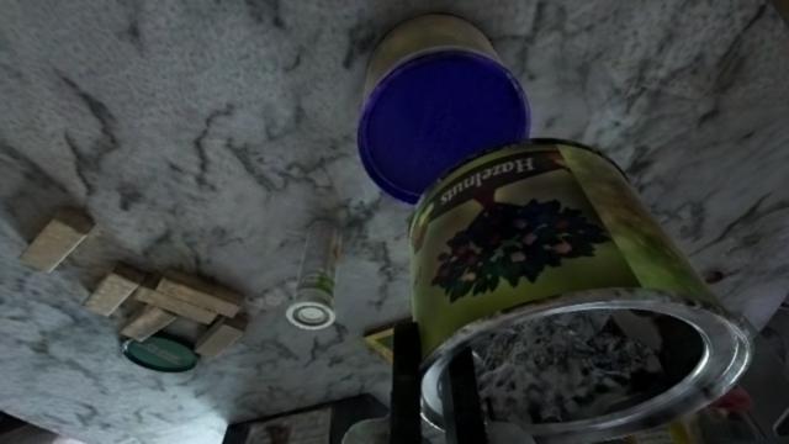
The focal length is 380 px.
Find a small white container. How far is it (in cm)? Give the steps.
Position in the image: (329, 238)
Endpoints: (302, 259), (337, 264)
Apparent size = √((337 − 302)² + (264 − 259)²) = 35 px
Physical size ≈ 2.7 cm
Distance = focal length × physical size / apparent size = 380 × 2.7 / 35 = 29.3 cm
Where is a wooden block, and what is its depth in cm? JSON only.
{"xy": [226, 333], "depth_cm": 40.7}
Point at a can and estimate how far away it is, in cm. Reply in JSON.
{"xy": [453, 30], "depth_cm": 19.1}
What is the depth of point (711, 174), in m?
0.293
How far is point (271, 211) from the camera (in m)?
0.313
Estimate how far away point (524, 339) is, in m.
0.125
